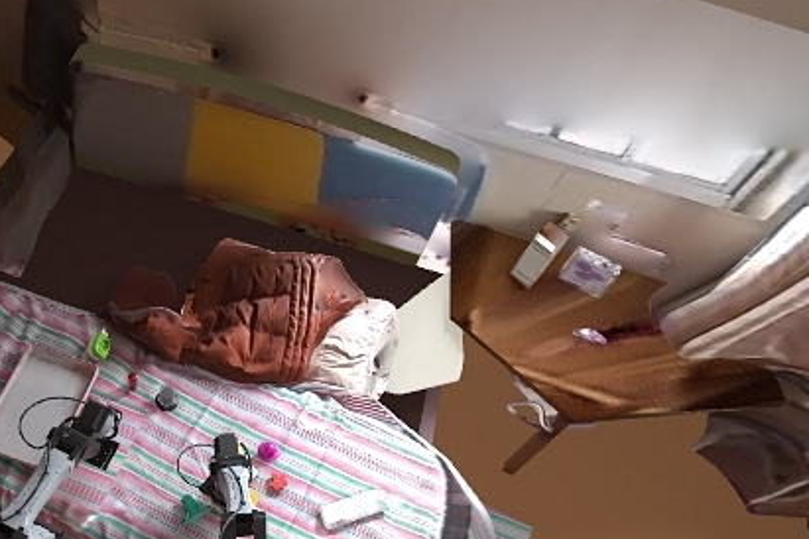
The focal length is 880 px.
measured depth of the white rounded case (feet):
7.3
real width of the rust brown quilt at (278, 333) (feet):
1.3
